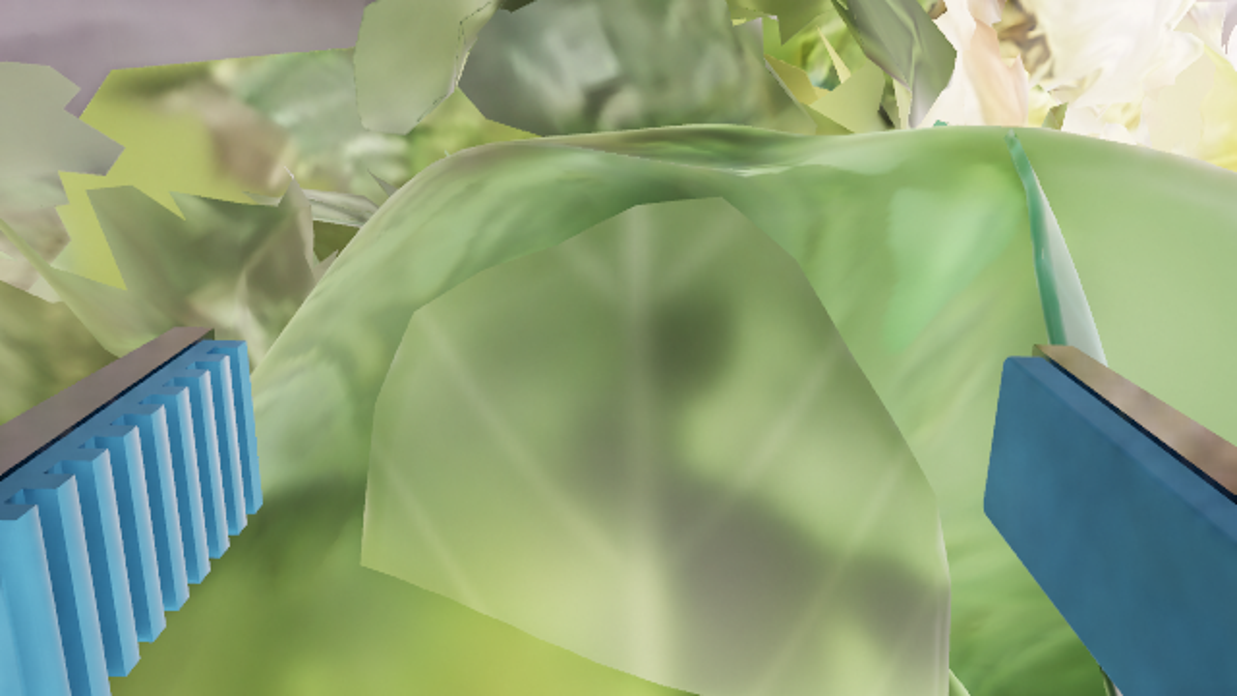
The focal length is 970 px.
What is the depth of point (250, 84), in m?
0.20
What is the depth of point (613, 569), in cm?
8.8
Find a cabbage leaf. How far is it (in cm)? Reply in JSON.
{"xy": [658, 509], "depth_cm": 8.8}
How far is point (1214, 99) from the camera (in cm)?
38.3
